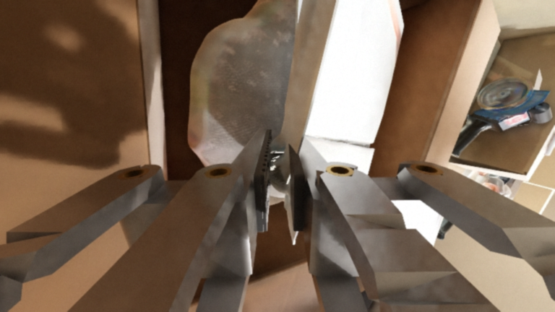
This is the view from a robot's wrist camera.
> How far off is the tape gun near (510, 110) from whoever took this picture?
0.456m.
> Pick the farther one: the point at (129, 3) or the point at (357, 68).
The point at (357, 68).
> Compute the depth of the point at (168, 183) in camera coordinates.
0.048m.
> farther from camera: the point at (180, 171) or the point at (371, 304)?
The point at (371, 304).
